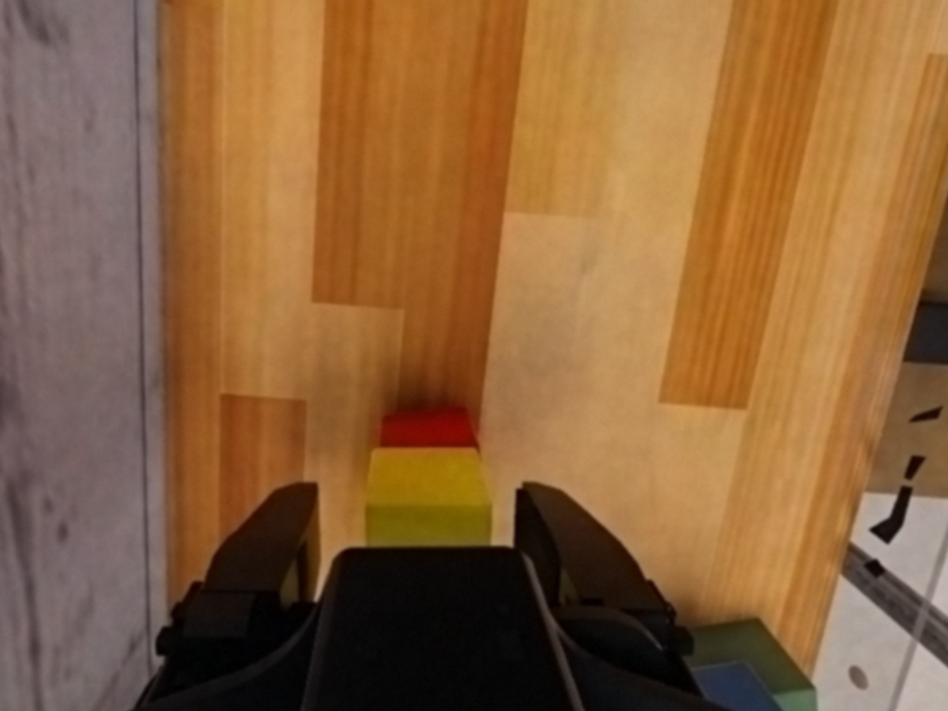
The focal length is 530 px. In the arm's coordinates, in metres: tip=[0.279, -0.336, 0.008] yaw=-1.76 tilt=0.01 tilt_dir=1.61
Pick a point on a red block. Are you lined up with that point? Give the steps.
Red block: pixel (442, 422)
Where the gripper would land: (417, 496)
Gap right in the image: about 0.008 m
Gap up in the image: about 0.016 m
Image right, in the arm's axes = (cos(yaw), sin(yaw)) = (cos(-1.76), sin(-1.76)) = (-0.188, -0.982)
Image up, in the arm's axes = (-sin(yaw), cos(yaw)) = (0.982, -0.188)
Move = gap right * image right + gap up * image up = 0.008 * (-0.188, -0.982) + 0.016 * (0.982, -0.188) = (0.014, -0.011) m
Goal = tip + move = (0.279, -0.336) + (0.014, -0.011) = (0.293, -0.347) m
Length of the move = sqrt(0.014^2 + (-0.011)^2) = 0.018 m
Lined up (within 0.02 m)? 0.018 < 0.02, so yes
